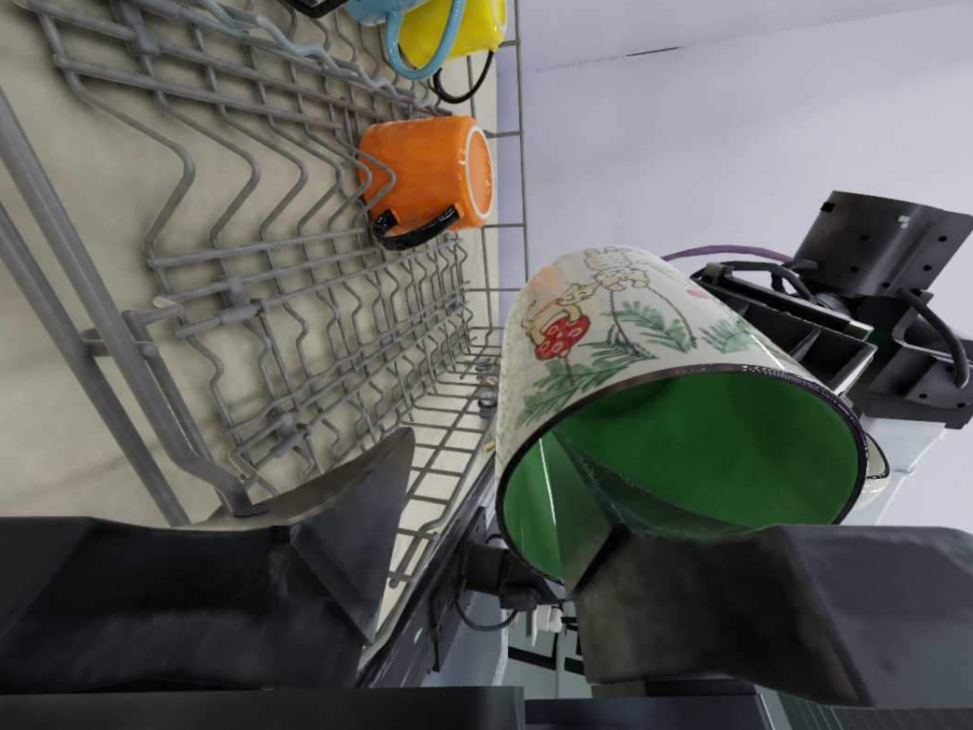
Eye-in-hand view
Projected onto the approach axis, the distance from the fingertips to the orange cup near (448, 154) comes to 210 mm.
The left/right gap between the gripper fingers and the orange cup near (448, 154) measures 28 mm to the left.
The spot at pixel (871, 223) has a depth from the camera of 216 mm.
